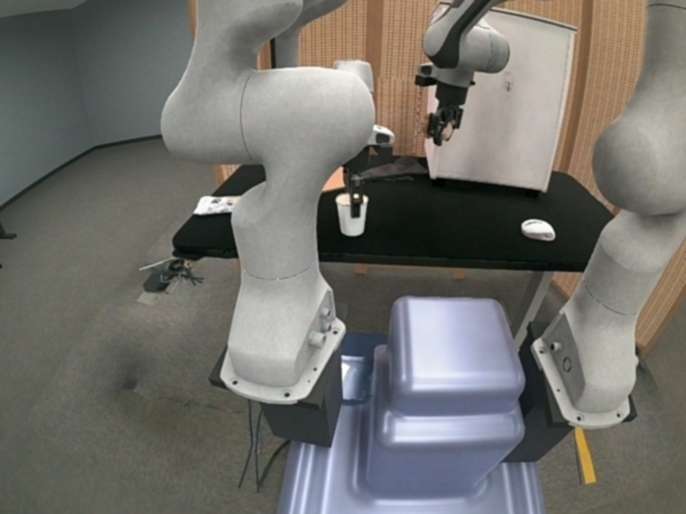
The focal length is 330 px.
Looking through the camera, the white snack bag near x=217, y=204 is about 89.1 cm away.
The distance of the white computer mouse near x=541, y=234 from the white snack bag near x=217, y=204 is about 88.8 cm.
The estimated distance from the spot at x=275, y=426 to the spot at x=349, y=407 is 21.0 cm.
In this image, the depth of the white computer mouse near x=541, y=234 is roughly 75.2 cm.
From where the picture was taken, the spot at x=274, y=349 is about 41.0 cm away.
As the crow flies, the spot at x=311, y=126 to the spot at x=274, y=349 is 27.4 cm.
